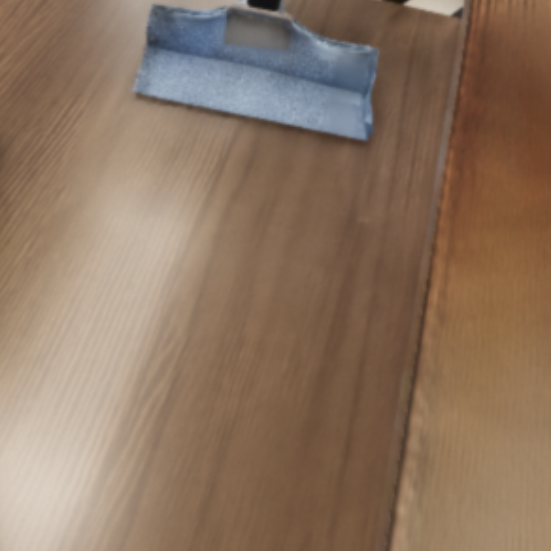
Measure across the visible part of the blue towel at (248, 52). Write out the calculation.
Real size ~ 16.9 cm
Edge pixels: (145, 31), (375, 79)
Apparent size = sqrt((375 - 145)**2 + (79 - 31)**2) = 235 px
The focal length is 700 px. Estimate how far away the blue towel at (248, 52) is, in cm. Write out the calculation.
Depth = focal length * real size / apparent size = 700 * 16.9 / 235 = 50.3 cm
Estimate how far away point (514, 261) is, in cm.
27.5
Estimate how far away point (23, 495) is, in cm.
33.5
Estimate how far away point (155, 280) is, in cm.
41.4
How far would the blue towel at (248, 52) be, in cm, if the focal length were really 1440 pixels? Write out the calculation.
Depth = focal length * real size / apparent size = 1440 * 16.9 / 235 = 103.6 cm
